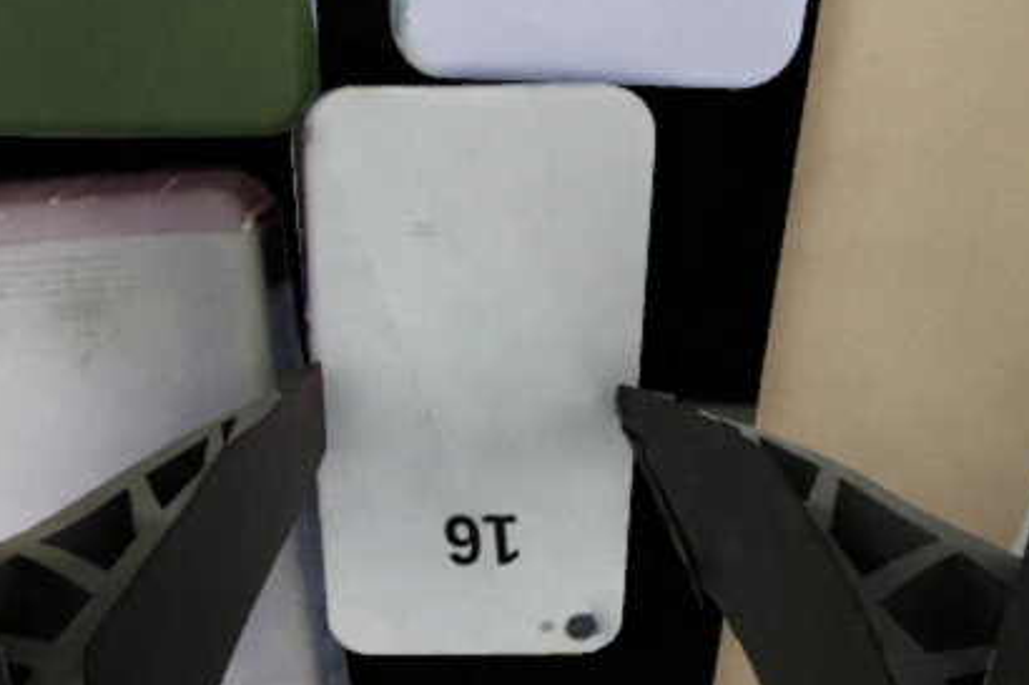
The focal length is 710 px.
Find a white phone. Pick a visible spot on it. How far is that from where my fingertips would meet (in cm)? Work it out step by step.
Where the fingertips would meet: pixel (476, 391), depth ≈ 13.3 cm
White phone: pixel (488, 500), depth ≈ 13.4 cm
Ahead = object depth - fingertip depth = 13.4 - 13.3 = 0.1 cm
Right of the fingertips ≈ 0.2 cm
Down from the fingertips ≈ 2.1 cm
Total distance = sqrt(ahead^2 + right^2 + down^2) = sqrt(0.1^2 + 0.2^2 + 2.1^2) = 2.1 cm
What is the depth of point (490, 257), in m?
0.120
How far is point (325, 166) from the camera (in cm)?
11.6
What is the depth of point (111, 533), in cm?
8.6
